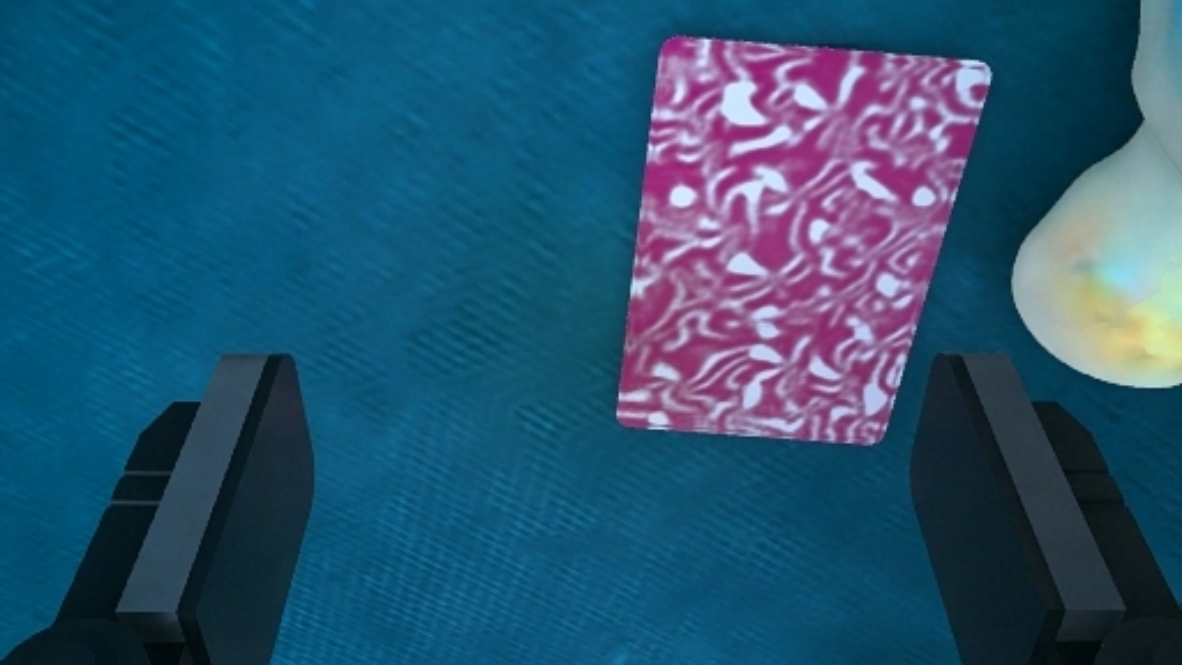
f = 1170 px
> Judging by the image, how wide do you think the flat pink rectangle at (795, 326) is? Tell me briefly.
That'd be about 2.2 inches.
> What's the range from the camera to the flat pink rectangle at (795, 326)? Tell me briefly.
About 9.1 inches.
